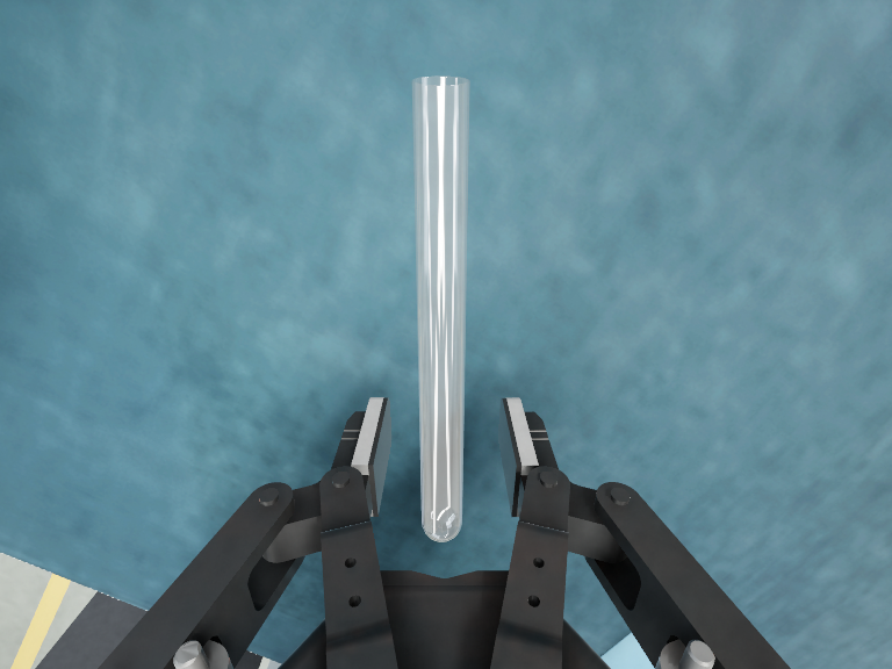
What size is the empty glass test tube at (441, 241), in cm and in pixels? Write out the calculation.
Physical size: about 19.2 cm
Opposite edges: (441, 75), (441, 542)
Size in the image = 542 - 75 = 467 px
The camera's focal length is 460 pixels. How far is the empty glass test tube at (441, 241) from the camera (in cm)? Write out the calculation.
Depth = focal length * physical size / size in the image = 460 * 19.2 / 467 = 18.9 cm
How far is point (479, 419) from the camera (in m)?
0.21
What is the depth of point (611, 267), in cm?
19.0
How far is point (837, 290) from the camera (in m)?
0.19
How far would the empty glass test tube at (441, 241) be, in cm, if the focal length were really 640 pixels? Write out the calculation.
Depth = focal length * physical size / size in the image = 640 * 19.2 / 467 = 26.3 cm
